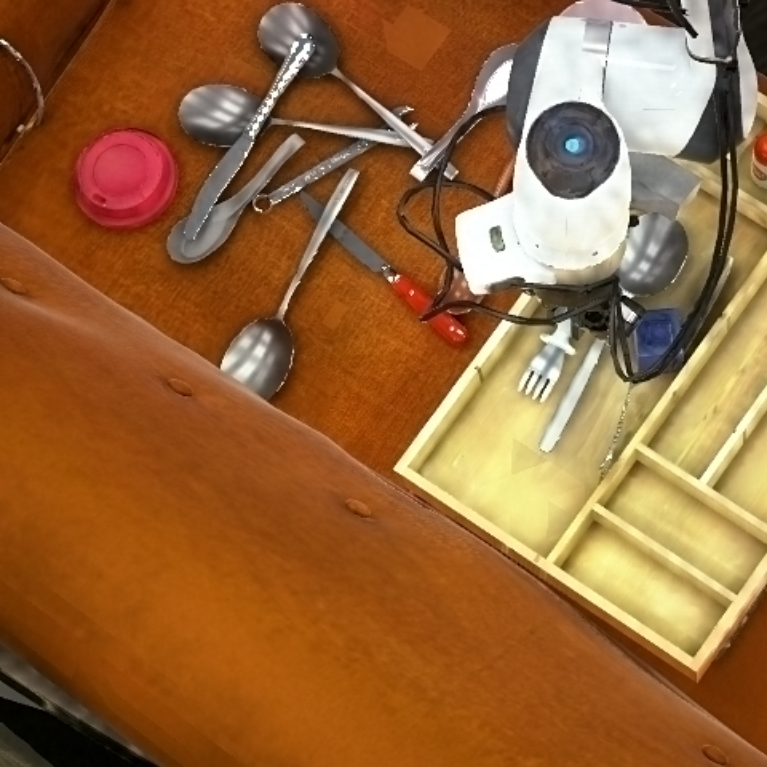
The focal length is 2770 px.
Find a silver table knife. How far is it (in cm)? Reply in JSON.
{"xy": [232, 160], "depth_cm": 251.3}
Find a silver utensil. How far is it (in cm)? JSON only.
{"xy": [262, 366], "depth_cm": 247.2}
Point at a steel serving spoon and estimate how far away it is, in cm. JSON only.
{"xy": [293, 15], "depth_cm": 255.8}
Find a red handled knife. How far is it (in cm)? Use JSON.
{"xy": [408, 288], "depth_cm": 247.3}
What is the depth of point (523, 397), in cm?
232.0
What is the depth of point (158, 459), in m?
2.095
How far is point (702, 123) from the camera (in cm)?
204.8
